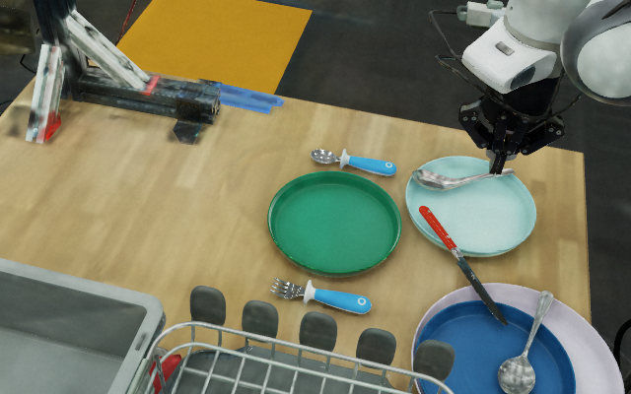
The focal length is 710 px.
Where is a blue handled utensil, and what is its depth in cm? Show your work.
Location: (327, 156)
Opposite edges: (310, 153), (396, 167)
Apparent size = √((396 − 310)² + (167 − 153)²) = 87 px
Real size ≈ 13.1 cm
Depth = focal length × real size ÷ apparent size = 710 × 13.1 ÷ 87 = 106.9 cm
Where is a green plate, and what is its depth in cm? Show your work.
Location: (339, 227)
Opposite edges: (267, 223), (402, 223)
Apparent size = 402 − 267 = 135 px
Real size ≈ 18.6 cm
Depth = focal length × real size ÷ apparent size = 710 × 18.6 ÷ 135 = 97.8 cm
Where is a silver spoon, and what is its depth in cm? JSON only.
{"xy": [515, 379], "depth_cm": 82.7}
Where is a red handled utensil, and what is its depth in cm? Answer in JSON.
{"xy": [482, 295], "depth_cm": 88.1}
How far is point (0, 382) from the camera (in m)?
0.793
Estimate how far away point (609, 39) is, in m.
0.591
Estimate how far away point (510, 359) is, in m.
0.837
